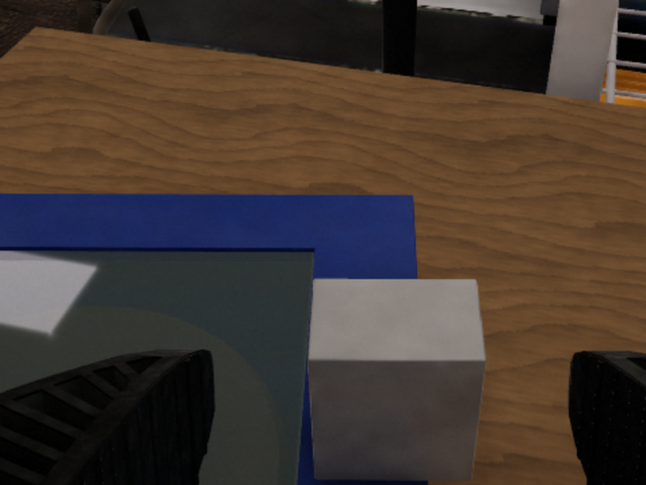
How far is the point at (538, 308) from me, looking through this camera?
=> 177 mm
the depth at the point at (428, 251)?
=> 191 mm
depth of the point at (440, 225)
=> 197 mm
